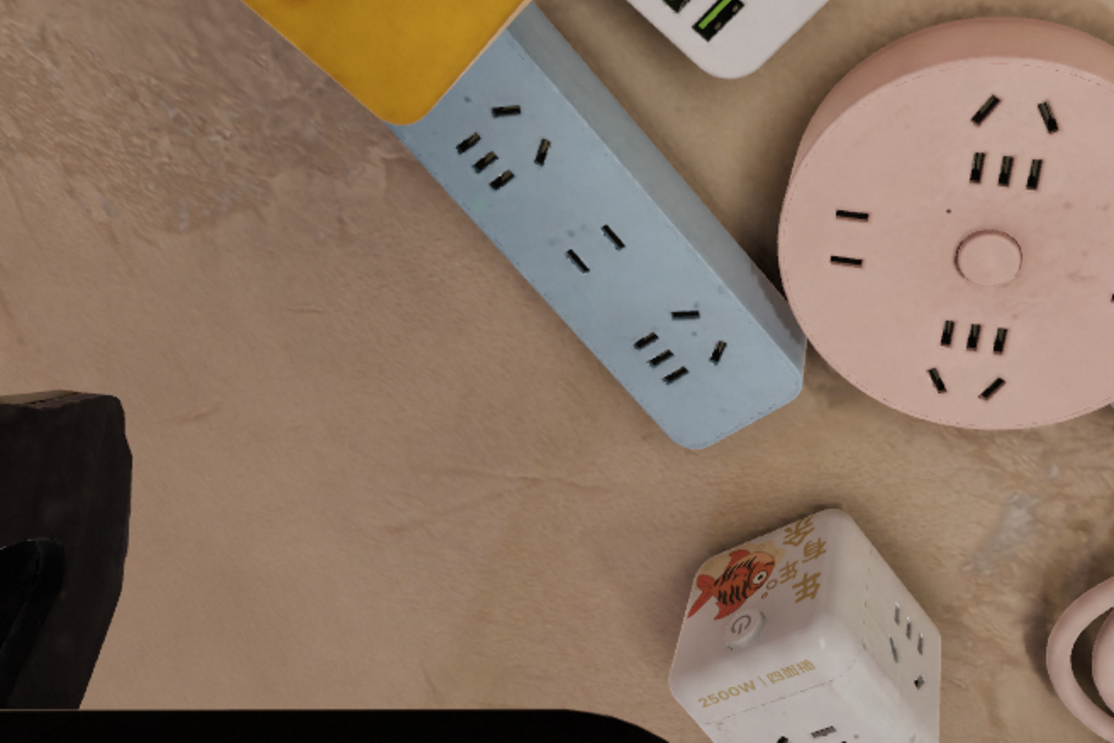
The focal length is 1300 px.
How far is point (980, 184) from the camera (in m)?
0.300
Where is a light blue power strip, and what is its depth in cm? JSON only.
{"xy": [551, 155], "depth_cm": 32.3}
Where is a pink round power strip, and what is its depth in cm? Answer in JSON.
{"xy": [1026, 262], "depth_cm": 30.6}
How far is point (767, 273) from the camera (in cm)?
35.9
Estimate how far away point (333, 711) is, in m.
0.030
